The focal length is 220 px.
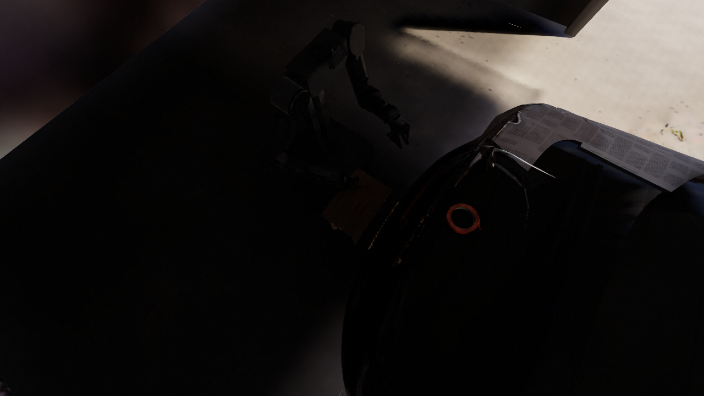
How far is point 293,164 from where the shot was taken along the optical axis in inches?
43.64

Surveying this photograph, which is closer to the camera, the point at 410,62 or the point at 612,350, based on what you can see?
the point at 612,350

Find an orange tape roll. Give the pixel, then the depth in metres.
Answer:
(463,205), 0.730 metres

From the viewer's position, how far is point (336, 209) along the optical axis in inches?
54.37

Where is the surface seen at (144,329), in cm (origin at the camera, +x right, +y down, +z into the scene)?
(-157.4, 99.8, 164.9)

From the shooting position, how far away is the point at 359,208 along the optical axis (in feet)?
4.522

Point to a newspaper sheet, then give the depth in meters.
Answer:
(533,122), 0.833 meters

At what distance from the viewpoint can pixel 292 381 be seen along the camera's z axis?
1.525 m

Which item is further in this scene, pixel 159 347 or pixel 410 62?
pixel 410 62

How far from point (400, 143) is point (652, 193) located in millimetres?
904

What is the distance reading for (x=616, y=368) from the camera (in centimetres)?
57.7

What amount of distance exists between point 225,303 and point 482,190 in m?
1.909

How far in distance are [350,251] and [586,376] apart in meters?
1.362

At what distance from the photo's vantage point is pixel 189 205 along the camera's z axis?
76.49 inches

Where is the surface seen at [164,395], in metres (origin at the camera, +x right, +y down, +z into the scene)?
(-1.308, 1.381, 1.519)

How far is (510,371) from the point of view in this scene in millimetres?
602

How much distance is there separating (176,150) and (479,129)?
2.947m

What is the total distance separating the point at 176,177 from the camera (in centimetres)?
203.1

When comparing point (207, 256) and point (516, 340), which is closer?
point (516, 340)
